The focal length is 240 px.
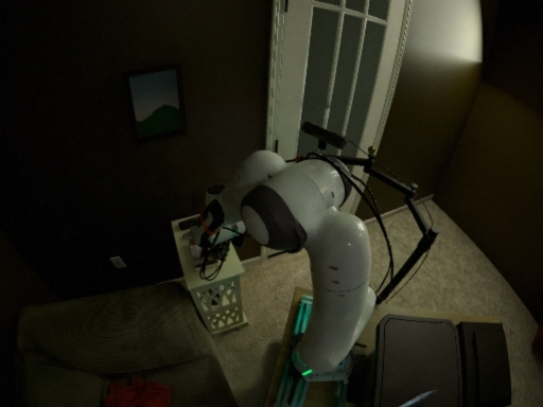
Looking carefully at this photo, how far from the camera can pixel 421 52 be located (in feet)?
3.981

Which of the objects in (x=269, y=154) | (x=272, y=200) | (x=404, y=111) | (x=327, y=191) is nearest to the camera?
(x=272, y=200)

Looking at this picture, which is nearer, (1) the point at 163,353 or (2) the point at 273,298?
(1) the point at 163,353

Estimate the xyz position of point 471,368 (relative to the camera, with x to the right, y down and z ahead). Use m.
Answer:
(0.822, 0.678, 0.591)

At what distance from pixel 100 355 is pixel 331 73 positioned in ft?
5.738

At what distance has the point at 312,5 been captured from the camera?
825 mm

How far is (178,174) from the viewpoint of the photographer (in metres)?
1.158

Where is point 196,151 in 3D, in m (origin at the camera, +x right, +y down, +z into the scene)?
(-0.361, -0.254, 1.121)

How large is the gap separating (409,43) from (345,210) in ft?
4.565

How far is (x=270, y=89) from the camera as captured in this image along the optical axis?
1.039 meters

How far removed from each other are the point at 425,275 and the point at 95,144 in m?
2.630

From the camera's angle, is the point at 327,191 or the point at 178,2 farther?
the point at 178,2

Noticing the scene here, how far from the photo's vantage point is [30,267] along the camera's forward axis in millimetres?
1008

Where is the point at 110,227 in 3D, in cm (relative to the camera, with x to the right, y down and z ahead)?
(-90.6, 13.4, 116.2)

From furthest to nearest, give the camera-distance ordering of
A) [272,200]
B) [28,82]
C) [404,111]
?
[404,111] → [28,82] → [272,200]

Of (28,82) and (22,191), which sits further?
(22,191)

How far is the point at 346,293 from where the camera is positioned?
0.374 m

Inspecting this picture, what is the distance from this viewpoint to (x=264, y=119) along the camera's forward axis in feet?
3.805

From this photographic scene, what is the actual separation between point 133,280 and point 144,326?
807mm

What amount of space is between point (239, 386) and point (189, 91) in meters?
1.638

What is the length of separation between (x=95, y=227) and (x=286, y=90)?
1.256 m

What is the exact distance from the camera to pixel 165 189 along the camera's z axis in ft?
3.868

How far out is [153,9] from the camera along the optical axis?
62.8cm
